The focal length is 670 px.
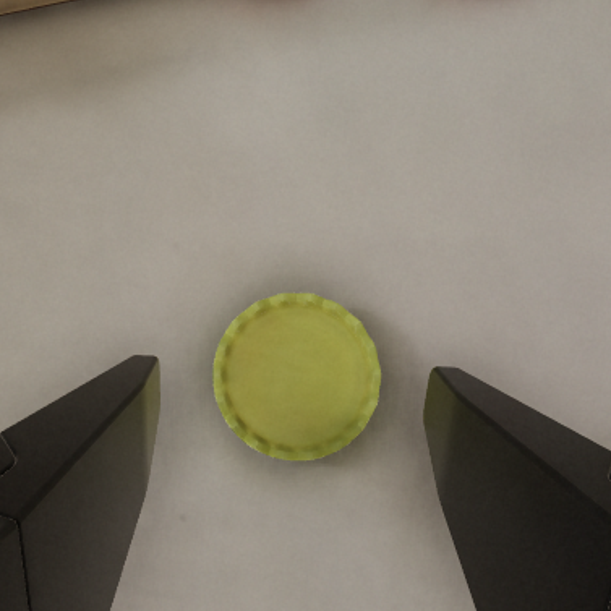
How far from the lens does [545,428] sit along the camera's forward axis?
0.277 feet

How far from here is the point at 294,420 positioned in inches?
4.95

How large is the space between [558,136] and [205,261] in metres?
0.08

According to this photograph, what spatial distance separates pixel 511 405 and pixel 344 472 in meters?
0.05

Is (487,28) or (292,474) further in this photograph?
(487,28)

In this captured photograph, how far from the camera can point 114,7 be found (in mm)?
145

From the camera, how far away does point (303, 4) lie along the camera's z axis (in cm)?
14.9

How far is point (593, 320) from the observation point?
14.1cm

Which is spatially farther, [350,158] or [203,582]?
[350,158]

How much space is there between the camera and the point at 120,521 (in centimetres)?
8.6

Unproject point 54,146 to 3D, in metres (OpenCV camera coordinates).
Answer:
(-0.052, -0.033, 0.137)

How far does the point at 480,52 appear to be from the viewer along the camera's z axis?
0.496ft

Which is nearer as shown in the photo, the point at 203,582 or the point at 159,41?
the point at 203,582

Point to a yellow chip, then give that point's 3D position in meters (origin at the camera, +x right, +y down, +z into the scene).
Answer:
[300, 367], at (-0.001, 0.012, 0.128)

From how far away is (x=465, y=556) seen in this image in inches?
3.65

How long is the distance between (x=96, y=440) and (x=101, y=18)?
0.11 m

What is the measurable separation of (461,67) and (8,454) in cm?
12.5

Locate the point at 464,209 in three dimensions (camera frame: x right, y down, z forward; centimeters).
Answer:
(3.3, -2.0, 14.3)
